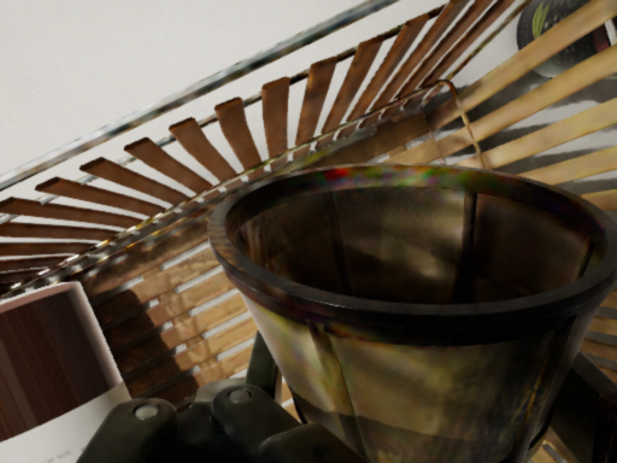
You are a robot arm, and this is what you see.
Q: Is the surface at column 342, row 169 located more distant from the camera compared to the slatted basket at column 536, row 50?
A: no
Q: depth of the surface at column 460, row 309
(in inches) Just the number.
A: 3.6
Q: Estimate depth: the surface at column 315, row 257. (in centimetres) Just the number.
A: 16.7
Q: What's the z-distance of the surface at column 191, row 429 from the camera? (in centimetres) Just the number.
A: 11.4
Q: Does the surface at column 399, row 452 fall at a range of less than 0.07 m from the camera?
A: no
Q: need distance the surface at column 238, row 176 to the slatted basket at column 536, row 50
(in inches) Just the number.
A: 4.9
